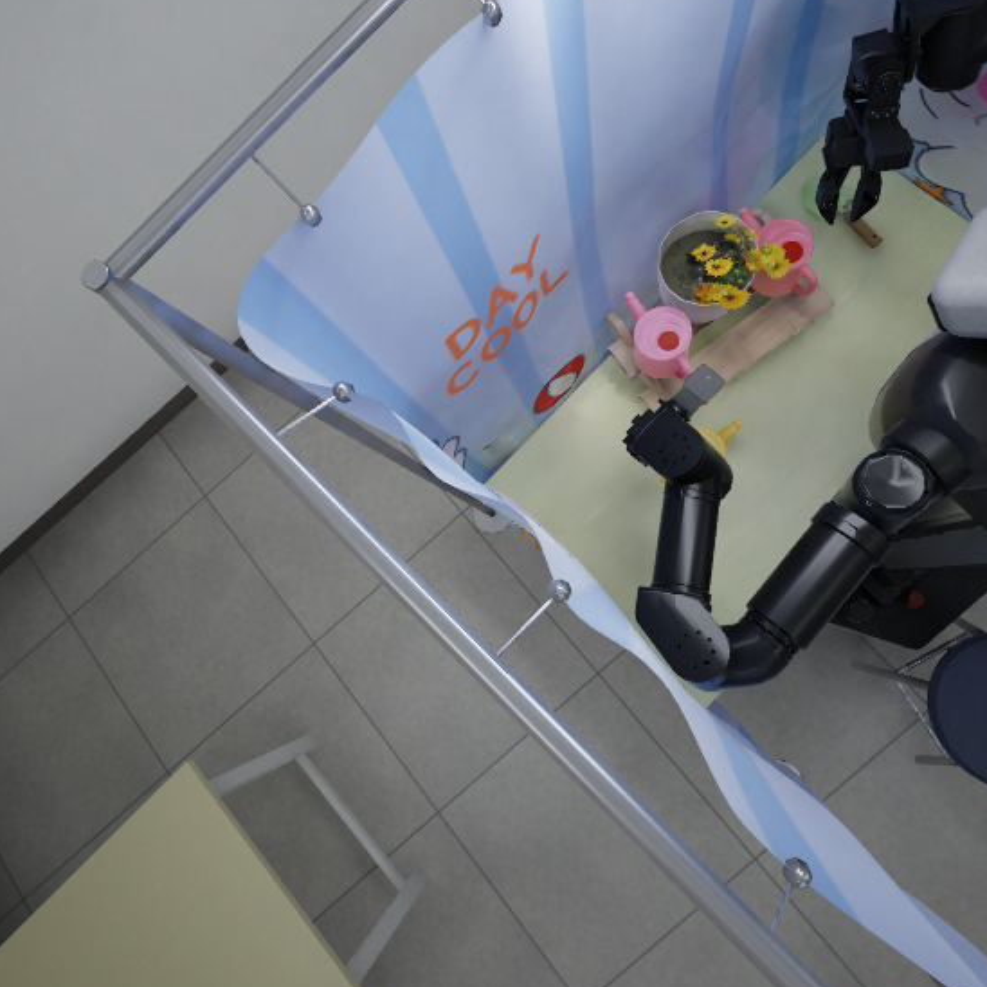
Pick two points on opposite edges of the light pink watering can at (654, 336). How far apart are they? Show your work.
Actual size ≈ 9.7 cm
Opposite edges: (634, 340), (691, 331)
Size in the image = √((691 − 634)² + (340 − 331)²) = 58 px
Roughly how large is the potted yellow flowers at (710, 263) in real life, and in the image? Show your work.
Actual size ≈ 18.5 cm
Opposite edges: (663, 299), (754, 231)
Size in the image = √((754 − 663)² + (299 − 231)²) = 114 px
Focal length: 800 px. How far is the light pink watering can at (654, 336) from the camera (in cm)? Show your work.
Distance from the camera = focal length × actual size ÷ size in the image = 800 × 9.7 ÷ 58 = 133.8 cm
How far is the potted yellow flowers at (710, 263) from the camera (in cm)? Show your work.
Distance from the camera = focal length × actual size ÷ size in the image = 800 × 18.5 ÷ 114 = 129.8 cm
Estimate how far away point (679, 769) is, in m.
2.157
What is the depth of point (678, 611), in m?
0.978
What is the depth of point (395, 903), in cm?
198.6
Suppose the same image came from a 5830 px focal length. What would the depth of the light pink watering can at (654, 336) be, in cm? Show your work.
Distance from the camera = focal length × actual size ÷ size in the image = 5830 × 9.7 ÷ 58 = 975.0 cm
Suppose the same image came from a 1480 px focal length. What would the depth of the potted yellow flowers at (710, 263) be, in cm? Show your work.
Distance from the camera = focal length × actual size ÷ size in the image = 1480 × 18.5 ÷ 114 = 240.2 cm
